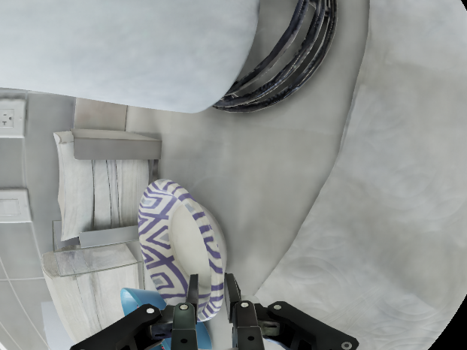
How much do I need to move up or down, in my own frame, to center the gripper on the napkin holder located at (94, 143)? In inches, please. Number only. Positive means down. -4.5
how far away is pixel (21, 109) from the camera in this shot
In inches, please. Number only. 9.9
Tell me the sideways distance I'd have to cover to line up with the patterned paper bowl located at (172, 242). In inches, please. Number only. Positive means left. 1.8
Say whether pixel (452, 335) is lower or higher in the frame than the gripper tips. lower
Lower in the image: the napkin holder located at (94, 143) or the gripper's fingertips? the gripper's fingertips
